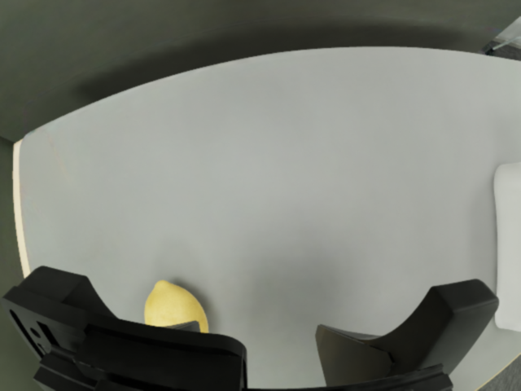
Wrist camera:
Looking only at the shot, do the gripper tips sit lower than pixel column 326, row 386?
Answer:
No
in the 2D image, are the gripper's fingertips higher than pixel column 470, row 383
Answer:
Yes
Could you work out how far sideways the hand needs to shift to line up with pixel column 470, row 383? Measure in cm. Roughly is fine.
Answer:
Right 36 centimeters
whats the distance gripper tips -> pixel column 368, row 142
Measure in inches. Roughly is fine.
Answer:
~9 inches
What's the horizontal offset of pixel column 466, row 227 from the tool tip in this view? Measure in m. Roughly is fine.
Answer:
Right 0.28 meters
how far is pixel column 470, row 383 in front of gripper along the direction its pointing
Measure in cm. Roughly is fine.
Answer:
~2 centimeters
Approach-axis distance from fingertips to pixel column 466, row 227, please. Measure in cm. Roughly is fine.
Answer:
~14 centimeters
